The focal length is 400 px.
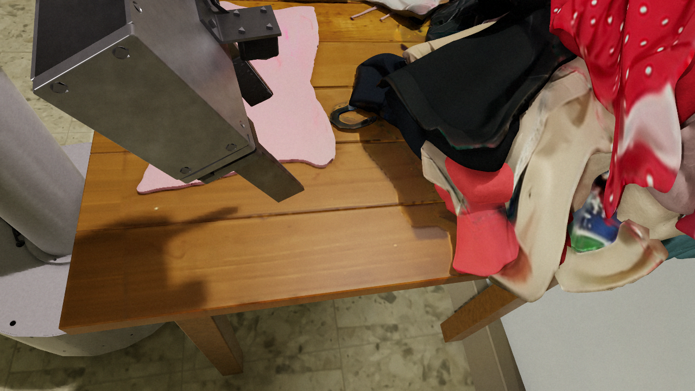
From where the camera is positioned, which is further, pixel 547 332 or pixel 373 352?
pixel 373 352

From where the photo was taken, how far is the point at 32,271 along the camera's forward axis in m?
0.891

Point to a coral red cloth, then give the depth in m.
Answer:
(488, 217), 0.450 m

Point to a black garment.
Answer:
(468, 114)

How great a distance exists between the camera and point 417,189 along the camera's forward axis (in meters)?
0.498

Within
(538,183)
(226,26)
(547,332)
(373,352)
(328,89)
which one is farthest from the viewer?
(373,352)

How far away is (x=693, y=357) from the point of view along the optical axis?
1.958ft

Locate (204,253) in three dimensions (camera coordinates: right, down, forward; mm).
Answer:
(-148, 60, 419)

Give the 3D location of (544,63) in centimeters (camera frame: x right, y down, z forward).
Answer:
(20.5, -13.7, 42.0)

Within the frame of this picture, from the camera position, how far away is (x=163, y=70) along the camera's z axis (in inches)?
5.94

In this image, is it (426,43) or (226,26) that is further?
(426,43)

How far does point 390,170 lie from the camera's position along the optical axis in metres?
0.508

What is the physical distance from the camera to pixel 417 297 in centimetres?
124.9

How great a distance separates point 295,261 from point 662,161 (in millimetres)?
337

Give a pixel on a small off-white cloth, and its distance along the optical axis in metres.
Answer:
[431,163], 0.455 metres

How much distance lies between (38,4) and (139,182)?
0.313m

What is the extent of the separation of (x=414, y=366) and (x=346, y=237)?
0.841 metres

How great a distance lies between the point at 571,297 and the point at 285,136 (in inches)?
27.48

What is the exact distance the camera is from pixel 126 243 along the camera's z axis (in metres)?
0.413

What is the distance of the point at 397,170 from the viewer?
1.669 ft
